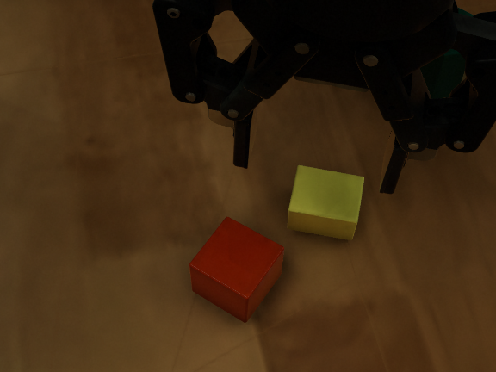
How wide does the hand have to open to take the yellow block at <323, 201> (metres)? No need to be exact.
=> About 0.03 meters
